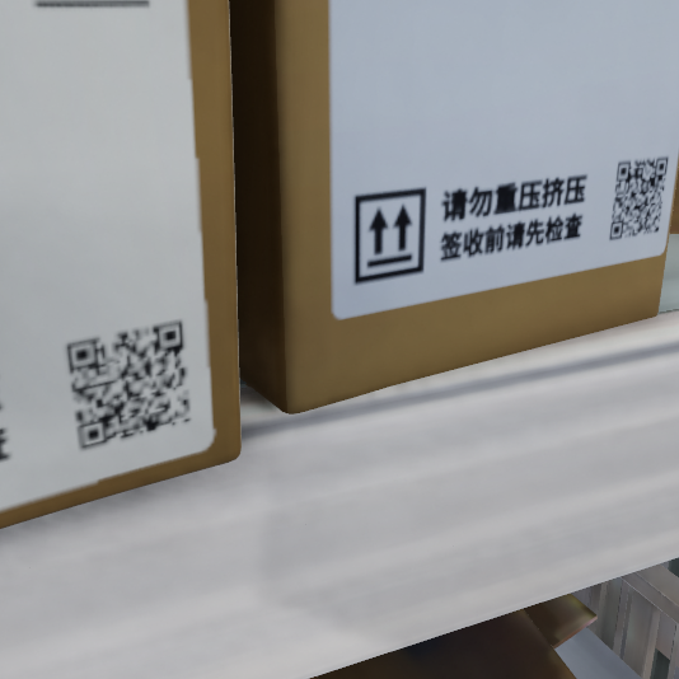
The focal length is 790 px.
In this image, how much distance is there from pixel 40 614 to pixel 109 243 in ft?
0.187

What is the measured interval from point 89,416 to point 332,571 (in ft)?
0.181

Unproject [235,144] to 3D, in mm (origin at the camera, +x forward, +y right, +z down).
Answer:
(113, -15, -28)

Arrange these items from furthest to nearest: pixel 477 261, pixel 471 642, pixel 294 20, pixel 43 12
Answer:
pixel 471 642
pixel 477 261
pixel 294 20
pixel 43 12

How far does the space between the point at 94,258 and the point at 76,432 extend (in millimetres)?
20

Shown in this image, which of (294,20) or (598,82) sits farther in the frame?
(598,82)

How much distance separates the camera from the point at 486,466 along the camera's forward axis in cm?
13.5

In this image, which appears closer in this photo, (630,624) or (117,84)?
(117,84)

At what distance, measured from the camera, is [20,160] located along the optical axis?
7.8cm

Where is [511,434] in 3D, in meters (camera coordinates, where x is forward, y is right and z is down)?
(0.135, 0.030, 0.016)

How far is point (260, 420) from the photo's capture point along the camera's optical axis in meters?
0.116

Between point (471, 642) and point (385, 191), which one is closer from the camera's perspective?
point (385, 191)

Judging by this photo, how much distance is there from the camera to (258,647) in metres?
0.127

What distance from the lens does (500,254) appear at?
12.9 cm

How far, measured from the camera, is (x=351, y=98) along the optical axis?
0.349 feet

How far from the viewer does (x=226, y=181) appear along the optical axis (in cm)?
9.0

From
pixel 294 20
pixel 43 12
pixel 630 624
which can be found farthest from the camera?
pixel 630 624

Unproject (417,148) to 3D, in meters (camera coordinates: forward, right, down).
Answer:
(0.115, 0.011, -0.028)

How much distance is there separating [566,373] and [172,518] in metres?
0.070

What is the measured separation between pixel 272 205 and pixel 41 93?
0.037 meters

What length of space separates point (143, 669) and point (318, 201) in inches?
2.97

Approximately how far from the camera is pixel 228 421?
100 mm

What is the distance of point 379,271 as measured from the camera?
117 mm
